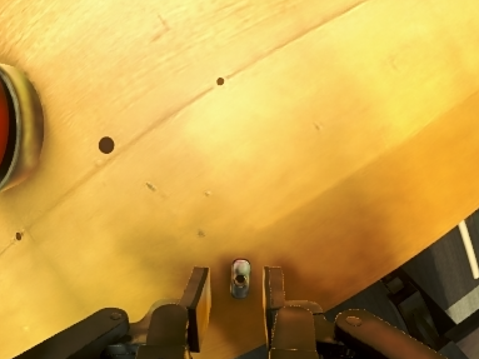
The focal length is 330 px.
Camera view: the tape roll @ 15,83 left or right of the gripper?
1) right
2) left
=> 2
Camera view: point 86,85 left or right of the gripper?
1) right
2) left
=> 2
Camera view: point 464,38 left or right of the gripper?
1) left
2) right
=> 2
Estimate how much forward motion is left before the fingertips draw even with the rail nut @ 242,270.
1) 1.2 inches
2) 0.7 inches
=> 1
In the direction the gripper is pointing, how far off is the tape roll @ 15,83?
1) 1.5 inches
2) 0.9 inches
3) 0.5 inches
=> 3
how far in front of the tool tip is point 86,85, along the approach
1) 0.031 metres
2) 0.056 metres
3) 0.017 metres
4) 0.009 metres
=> 1
